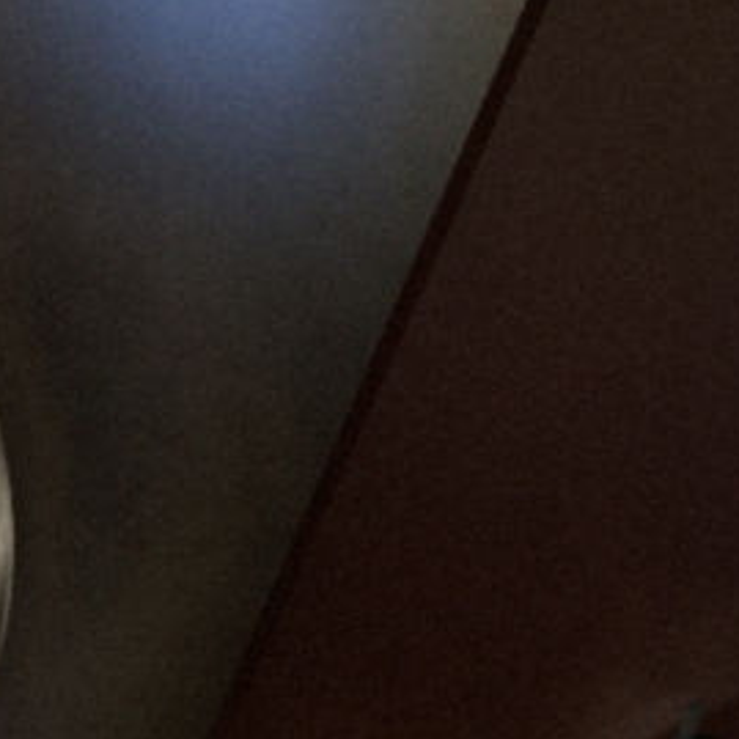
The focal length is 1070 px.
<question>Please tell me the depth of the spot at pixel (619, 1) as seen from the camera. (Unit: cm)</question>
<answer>19.3 cm</answer>
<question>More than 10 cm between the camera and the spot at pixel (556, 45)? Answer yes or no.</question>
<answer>yes</answer>
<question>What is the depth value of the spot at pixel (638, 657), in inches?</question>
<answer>7.7 in</answer>
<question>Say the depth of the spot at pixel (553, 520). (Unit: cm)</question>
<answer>19.7 cm</answer>
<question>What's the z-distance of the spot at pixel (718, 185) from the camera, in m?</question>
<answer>0.192 m</answer>
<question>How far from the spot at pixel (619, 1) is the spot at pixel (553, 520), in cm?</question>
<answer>9.1 cm</answer>
